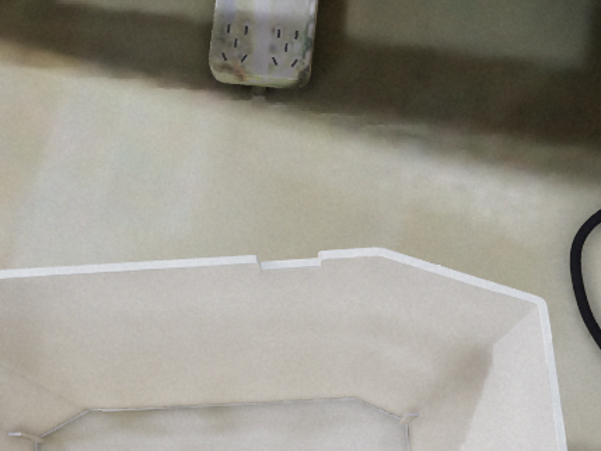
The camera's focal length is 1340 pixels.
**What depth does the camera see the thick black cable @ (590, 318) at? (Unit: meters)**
0.919 meters

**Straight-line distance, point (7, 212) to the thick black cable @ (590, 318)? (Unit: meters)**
0.416 meters

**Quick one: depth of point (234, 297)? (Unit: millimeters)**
536 millimeters

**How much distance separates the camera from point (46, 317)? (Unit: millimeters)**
556 millimeters

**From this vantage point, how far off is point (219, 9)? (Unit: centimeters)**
95.4 centimeters

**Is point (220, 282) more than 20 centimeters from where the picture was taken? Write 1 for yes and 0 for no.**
1

